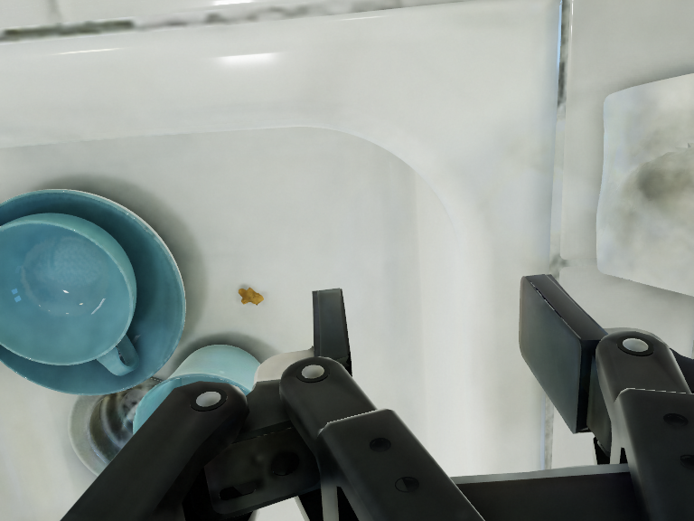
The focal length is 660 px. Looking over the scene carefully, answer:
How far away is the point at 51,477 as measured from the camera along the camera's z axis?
535 mm

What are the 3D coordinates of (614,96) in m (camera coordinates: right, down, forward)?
(0.083, -0.051, 0.206)

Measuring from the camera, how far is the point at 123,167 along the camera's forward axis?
1.439ft

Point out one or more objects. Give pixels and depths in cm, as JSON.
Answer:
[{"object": "blue cup", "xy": [46, 299], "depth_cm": 45.9}]

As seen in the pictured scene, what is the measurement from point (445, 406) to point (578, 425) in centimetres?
22.5

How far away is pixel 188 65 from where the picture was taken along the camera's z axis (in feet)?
0.73

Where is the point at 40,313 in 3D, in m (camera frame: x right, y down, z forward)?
(-0.210, 0.036, 0.455)

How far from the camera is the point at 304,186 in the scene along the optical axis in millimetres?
441

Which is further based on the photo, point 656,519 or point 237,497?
point 237,497

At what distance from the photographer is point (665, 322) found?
25.7 centimetres

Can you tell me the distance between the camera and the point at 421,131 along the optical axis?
22.8 cm

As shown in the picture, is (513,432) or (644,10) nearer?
(644,10)

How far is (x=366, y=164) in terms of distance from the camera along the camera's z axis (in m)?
0.43

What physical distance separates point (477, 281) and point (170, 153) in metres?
0.26

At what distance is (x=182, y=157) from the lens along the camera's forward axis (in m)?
0.43

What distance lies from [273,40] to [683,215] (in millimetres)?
154

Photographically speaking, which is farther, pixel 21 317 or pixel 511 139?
pixel 21 317
